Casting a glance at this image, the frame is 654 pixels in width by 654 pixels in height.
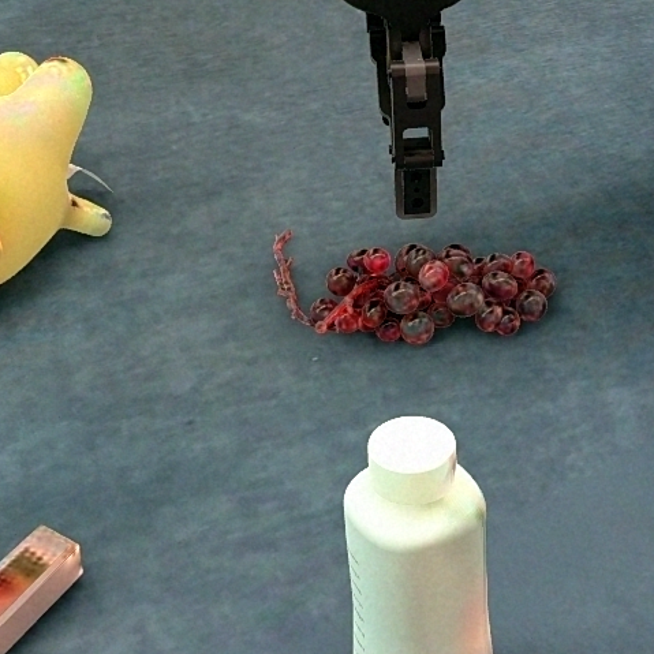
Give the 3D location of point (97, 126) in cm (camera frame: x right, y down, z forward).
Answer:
(-14.3, -12.5, 169.1)

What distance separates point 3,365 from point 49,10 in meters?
0.384

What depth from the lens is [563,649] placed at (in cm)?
130.1

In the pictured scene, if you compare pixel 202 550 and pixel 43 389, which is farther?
pixel 43 389

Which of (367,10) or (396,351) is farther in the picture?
(396,351)

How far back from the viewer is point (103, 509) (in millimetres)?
1400

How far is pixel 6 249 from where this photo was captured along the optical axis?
1.517 meters

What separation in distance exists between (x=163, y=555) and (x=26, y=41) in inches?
20.47

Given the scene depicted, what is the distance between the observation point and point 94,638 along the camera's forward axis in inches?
52.12

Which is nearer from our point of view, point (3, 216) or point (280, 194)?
point (3, 216)

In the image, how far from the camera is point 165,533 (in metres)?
1.383

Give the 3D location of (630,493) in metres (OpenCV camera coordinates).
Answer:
(0.156, 0.086, 1.389)

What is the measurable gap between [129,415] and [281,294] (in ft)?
0.420

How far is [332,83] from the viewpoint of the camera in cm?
171.6

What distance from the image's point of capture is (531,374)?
4.825ft

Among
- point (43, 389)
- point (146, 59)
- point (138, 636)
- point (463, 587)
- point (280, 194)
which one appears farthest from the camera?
point (146, 59)

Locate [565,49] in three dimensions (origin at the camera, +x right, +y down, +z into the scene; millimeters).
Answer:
(153, -178, 1734)

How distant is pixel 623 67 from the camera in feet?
5.624

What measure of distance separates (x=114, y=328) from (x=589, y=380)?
0.270 meters

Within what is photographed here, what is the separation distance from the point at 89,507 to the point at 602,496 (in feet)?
0.870

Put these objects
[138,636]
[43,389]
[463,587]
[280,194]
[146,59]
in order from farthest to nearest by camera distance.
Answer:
[146,59], [280,194], [43,389], [138,636], [463,587]

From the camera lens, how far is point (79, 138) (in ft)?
5.513

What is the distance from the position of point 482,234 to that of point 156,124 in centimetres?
23.8
